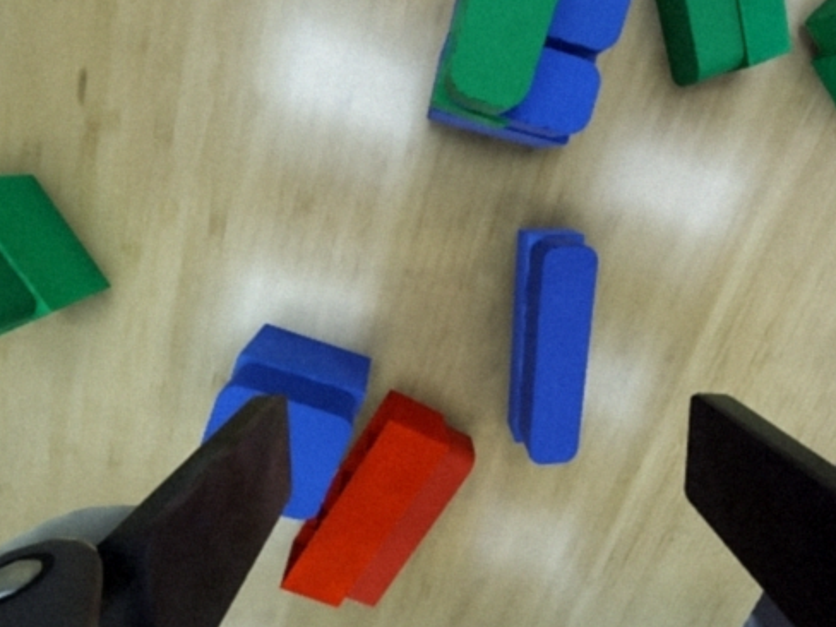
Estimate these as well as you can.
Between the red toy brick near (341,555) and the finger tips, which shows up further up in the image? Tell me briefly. In the image, the finger tips appear further up.
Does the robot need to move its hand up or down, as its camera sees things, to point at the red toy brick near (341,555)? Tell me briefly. Down from the camera's view.
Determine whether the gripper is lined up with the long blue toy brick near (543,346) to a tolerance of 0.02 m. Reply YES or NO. NO
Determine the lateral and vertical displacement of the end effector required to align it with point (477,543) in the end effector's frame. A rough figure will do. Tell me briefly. The gripper should go 0.01 m right and 0.18 m down.
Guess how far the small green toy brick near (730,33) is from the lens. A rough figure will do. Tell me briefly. Close to 0.19 m.
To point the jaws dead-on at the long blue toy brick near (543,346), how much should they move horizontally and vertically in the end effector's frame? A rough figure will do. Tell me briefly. It's 0.04 m right and 0.02 m down.
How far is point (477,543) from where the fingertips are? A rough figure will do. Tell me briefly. It measures 0.25 m.
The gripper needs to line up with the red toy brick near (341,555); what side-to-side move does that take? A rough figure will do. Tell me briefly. Should be 0.07 m left.
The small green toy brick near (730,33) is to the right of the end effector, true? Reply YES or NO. YES
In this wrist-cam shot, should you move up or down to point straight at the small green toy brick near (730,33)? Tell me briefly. Up, toward the small green toy brick near (730,33).
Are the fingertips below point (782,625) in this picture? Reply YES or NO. NO.
